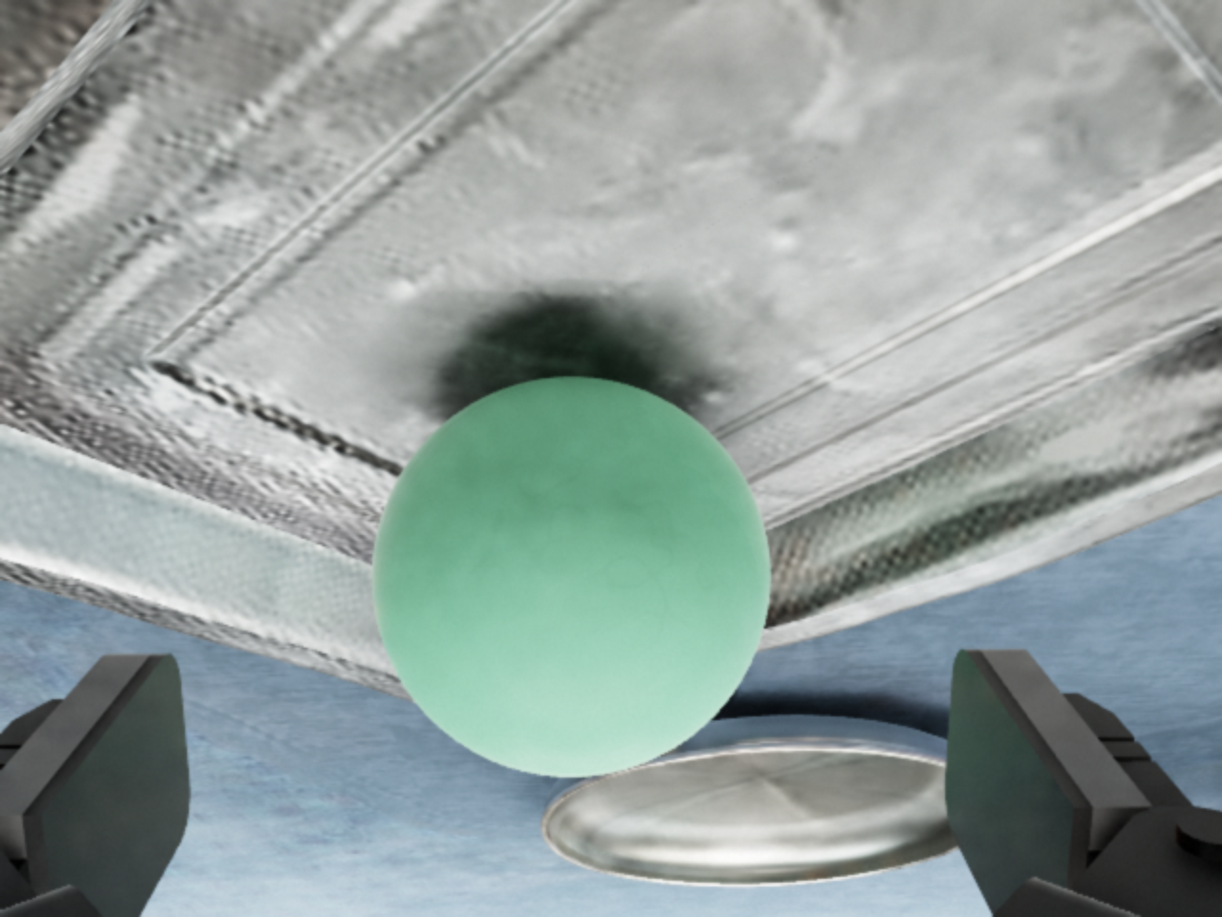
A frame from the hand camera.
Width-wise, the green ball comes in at 6cm.
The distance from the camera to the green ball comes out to 18cm.
